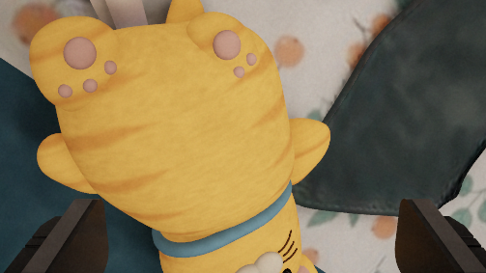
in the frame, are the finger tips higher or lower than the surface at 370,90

lower

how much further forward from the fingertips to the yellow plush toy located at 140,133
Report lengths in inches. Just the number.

3.0

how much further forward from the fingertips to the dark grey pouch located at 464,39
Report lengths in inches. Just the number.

8.5

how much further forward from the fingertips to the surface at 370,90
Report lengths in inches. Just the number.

8.6

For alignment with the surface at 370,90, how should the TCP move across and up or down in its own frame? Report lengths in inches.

3.7 right and 0.6 down

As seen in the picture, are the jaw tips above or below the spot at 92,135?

below

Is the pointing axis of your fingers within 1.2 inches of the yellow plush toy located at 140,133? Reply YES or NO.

NO

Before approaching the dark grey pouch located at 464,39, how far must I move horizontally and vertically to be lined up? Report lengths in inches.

6.1 right and 0.9 up

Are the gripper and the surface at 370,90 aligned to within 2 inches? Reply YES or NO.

NO

